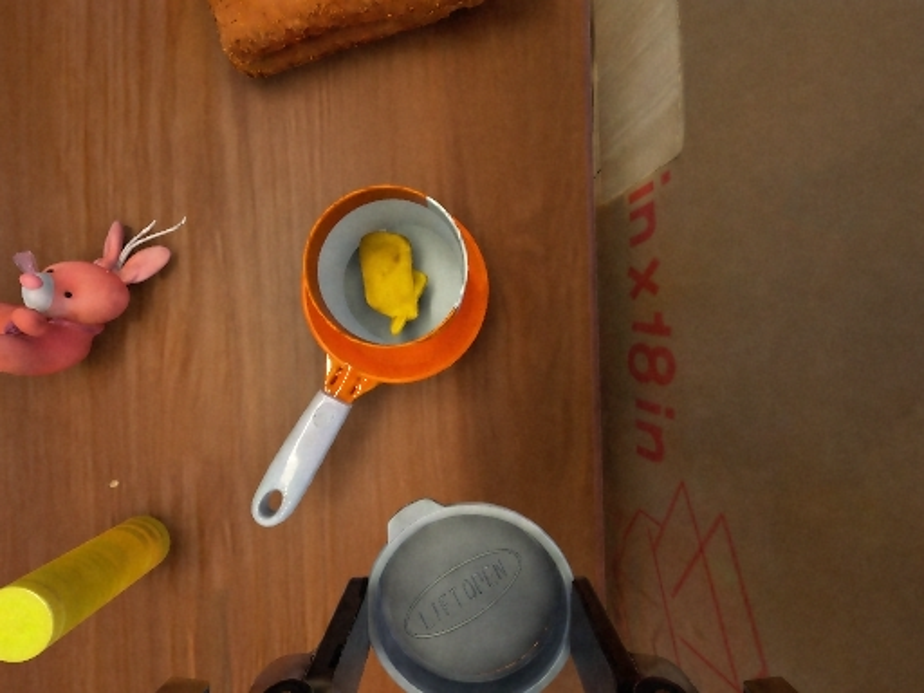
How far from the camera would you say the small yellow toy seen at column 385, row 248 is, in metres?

0.181 metres.

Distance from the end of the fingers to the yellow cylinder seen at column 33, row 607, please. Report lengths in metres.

0.170 metres.

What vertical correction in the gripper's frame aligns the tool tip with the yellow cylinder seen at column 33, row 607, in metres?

Down: 0.019 metres.

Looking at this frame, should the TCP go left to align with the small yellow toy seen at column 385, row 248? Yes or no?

Yes.

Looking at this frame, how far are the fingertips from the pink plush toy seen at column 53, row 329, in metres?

0.223 metres.

